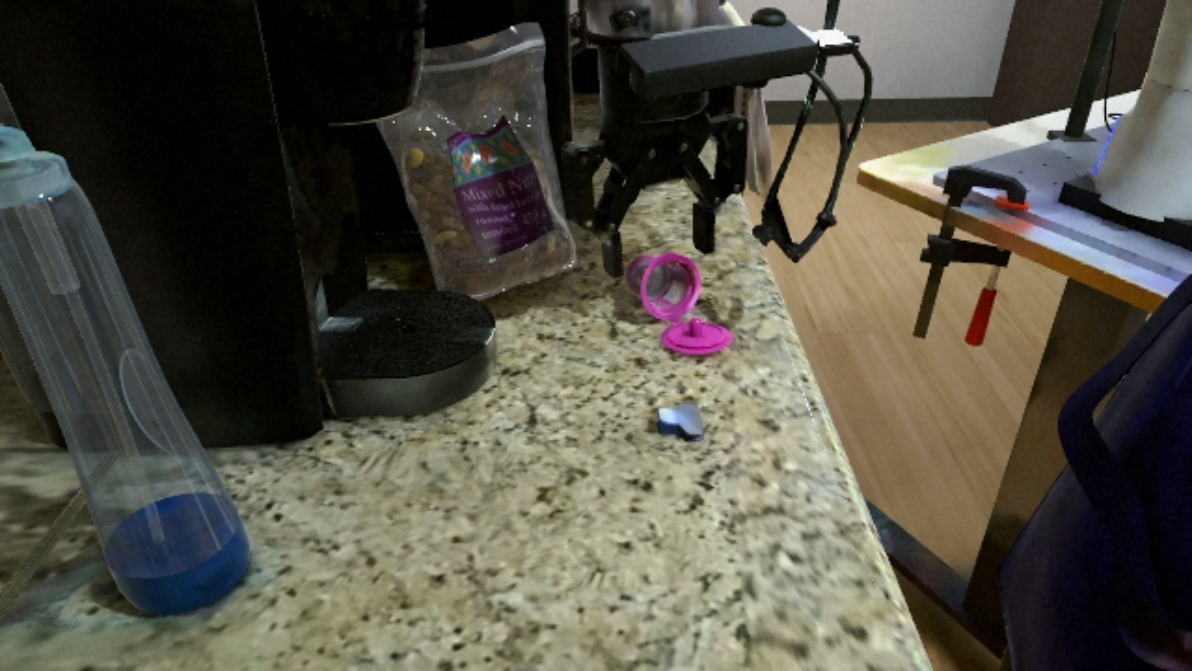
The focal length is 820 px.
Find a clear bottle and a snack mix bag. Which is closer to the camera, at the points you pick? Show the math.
Clear bottle: at (129, 468), depth ≈ 36.0 cm
Snack mix bag: at (481, 135), depth ≈ 63.5 cm
Compare the depths: 36.0 < 63.5
Closer to the camera: clear bottle
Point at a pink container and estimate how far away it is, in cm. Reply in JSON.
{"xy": [675, 289], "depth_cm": 65.0}
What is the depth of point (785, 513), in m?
0.456
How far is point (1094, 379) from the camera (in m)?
0.486
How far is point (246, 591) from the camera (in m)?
0.417
